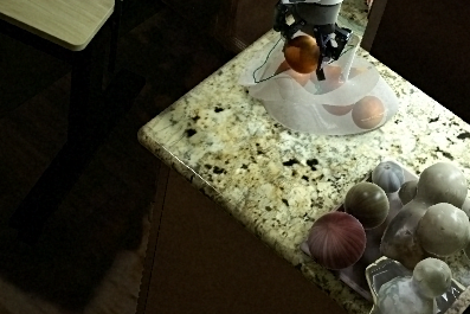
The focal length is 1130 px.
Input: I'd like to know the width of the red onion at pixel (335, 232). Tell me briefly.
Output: The red onion at pixel (335, 232): about 10 cm.
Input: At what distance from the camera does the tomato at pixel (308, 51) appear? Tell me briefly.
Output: Around 198 cm.
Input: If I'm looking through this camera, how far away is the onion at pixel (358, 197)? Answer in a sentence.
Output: I'd estimate 193 cm.
